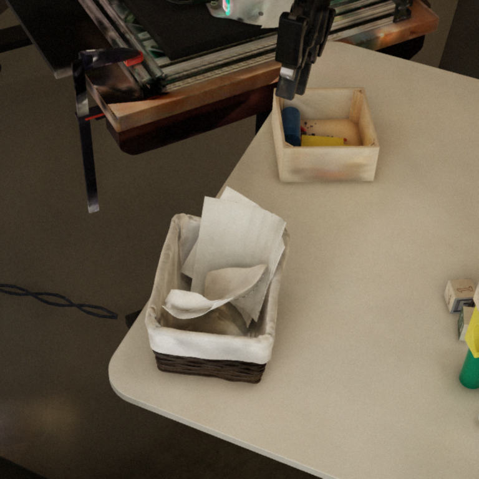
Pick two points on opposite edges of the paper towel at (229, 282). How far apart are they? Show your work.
True span ≈ 12.9 cm
Opposite edges: (165, 310), (266, 267)
Apparent span = √((266 - 165)² + (310 - 267)²) = 110 px
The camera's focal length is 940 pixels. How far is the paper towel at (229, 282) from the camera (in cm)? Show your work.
Distance from the camera = focal length × true span / apparent span = 940 × 12.9 / 110 = 110.2 cm
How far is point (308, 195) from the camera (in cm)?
129.0
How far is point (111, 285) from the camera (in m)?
2.112
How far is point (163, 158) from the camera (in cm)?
241.2
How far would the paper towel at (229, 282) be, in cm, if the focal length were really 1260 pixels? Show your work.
Distance from the camera = focal length × true span / apparent span = 1260 × 12.9 / 110 = 147.8 cm
